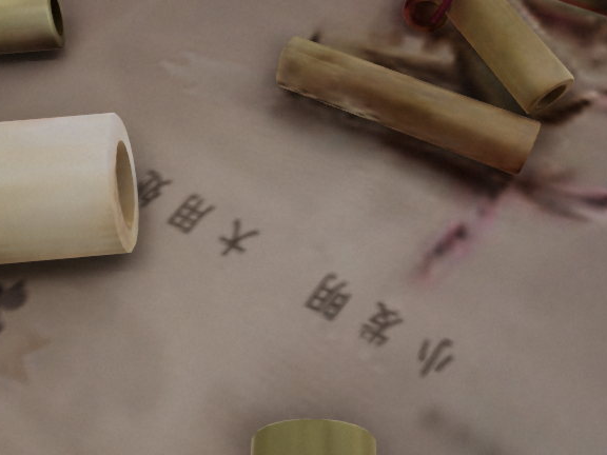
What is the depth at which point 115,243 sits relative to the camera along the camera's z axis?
12.1 centimetres

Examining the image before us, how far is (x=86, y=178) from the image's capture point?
11.4 cm

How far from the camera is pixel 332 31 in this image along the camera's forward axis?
0.594 ft

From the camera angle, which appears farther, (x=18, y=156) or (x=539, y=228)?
(x=539, y=228)

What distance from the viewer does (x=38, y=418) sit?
0.381ft

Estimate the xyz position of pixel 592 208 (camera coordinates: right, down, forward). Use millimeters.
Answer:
(70, -5, 149)

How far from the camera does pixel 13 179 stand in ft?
0.37

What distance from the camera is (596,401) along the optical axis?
0.12 m

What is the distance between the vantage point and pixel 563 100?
6.63 inches

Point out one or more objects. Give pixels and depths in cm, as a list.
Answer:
- reed tubes (311, 64): 15.4 cm

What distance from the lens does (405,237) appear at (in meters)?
0.14

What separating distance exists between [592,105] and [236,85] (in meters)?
0.10

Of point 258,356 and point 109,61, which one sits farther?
point 109,61

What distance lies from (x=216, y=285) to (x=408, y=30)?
0.10m

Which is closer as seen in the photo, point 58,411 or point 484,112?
point 58,411

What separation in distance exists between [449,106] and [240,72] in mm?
60

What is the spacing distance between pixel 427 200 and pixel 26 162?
0.09 m

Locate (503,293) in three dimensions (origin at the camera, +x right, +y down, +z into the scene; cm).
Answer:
(4.4, 1.5, 13.5)
